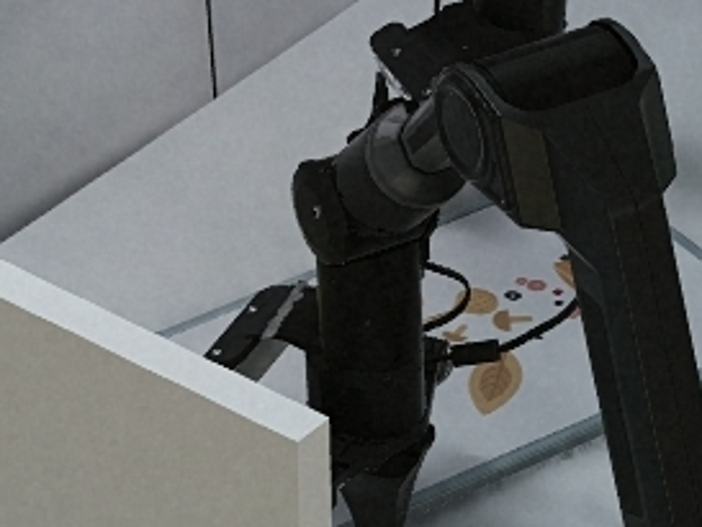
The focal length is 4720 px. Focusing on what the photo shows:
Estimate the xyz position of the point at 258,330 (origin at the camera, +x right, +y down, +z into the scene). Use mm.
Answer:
(-51, 37, 2616)

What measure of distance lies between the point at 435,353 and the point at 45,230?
0.365 m

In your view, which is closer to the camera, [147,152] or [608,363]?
[608,363]

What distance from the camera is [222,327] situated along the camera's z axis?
2834mm

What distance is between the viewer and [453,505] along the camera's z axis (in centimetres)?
271.1

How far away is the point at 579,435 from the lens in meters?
2.748

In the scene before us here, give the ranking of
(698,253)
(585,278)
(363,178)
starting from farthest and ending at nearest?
(698,253) → (363,178) → (585,278)

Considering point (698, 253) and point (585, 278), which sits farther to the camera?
point (698, 253)

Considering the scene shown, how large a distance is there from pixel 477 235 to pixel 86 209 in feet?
0.817

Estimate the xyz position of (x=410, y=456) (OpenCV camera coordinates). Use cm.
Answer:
(3.3, 10.7, 263.0)

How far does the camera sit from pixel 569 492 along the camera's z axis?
8.922 ft

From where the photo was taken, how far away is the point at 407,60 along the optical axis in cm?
286.3

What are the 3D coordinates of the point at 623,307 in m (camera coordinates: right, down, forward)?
(0.131, 0.021, 2.269)

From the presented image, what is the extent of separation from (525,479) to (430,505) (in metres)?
0.064

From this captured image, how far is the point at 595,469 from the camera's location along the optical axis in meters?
2.737

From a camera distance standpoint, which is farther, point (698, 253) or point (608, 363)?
point (698, 253)

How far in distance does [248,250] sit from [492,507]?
0.969 feet

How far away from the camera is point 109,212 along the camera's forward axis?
2.956 meters

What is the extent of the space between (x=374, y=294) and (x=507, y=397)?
0.246 meters

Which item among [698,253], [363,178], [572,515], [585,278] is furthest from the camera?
[698,253]

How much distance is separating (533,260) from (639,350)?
616 millimetres

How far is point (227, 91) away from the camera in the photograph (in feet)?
10.060

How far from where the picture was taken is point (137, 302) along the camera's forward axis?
9.440 ft
